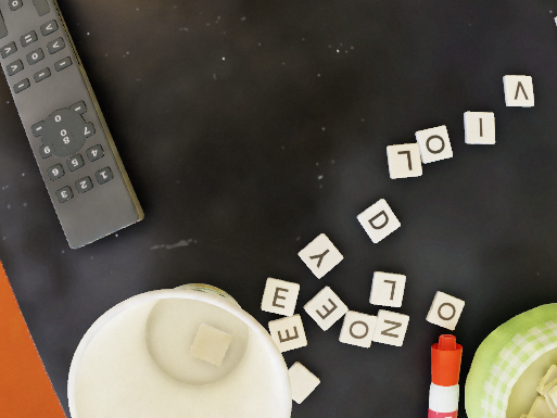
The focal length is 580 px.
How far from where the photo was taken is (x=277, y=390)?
228mm

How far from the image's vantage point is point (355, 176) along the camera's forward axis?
324mm

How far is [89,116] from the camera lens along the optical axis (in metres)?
0.291

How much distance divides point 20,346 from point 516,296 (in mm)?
668

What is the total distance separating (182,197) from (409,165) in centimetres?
12.9

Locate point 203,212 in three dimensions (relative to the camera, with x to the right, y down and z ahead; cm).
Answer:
(-4.2, 0.2, 31.9)

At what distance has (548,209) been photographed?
1.093 feet

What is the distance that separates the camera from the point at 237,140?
1.047 ft

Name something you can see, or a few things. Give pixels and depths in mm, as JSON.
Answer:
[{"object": "dark grey remote control", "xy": [108, 191], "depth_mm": 291}, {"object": "white patterned cup", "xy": [175, 399], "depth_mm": 295}]

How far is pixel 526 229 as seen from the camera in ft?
1.091

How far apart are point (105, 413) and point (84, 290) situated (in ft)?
0.325

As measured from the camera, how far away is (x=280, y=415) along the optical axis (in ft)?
0.713

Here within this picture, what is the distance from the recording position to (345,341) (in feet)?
1.058

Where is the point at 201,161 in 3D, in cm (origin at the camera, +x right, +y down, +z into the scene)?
(-4.2, -2.7, 31.8)

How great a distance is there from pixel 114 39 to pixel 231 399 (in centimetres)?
21.0
